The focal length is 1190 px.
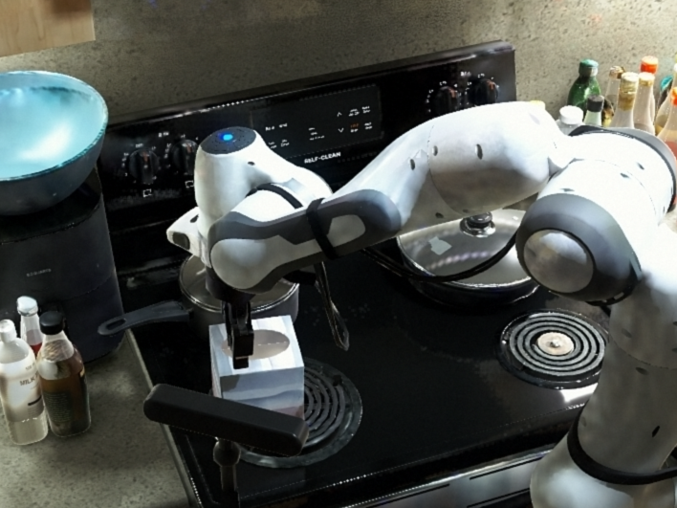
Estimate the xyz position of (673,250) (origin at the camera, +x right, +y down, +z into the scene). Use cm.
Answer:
(31.7, -0.4, 115.6)

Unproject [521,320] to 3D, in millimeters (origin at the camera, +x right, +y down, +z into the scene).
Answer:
(295, 106, 1954)

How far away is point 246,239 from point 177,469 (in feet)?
1.911

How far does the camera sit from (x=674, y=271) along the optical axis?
1.143 m

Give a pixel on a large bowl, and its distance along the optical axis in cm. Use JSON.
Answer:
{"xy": [24, 143], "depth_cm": 186.7}

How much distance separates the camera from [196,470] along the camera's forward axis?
167.2cm

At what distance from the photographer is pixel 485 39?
2.195 metres

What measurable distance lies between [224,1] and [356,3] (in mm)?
241

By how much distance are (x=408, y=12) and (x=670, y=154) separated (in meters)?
0.968

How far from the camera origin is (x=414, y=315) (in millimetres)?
1960

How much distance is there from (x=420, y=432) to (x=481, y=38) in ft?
2.629

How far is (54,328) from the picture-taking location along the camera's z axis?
5.518 ft

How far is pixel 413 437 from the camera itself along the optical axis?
68.58 inches

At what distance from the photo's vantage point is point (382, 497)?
1709 mm

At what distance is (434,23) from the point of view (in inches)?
83.94
